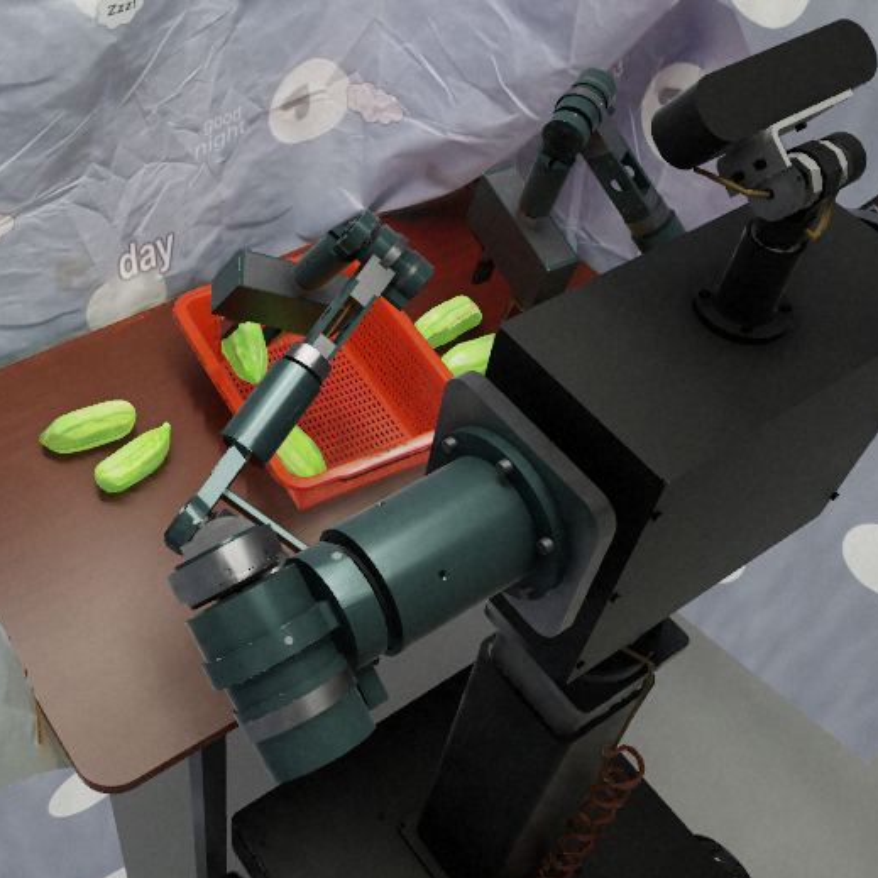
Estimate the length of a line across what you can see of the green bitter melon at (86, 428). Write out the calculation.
Real size ≈ 11.9 cm
Endpoints: (42, 443), (135, 412)
Apparent size = √((135 - 42)² + (443 - 412)²) = 98 px
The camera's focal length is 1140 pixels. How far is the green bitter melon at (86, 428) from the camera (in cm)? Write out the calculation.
Depth = focal length × real size / apparent size = 1140 × 11.9 / 98 = 138.4 cm
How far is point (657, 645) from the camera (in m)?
1.118
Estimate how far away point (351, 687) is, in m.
0.697
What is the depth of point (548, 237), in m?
1.278
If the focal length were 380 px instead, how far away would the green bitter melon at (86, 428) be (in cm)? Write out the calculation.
Depth = focal length × real size / apparent size = 380 × 11.9 / 98 = 46.1 cm
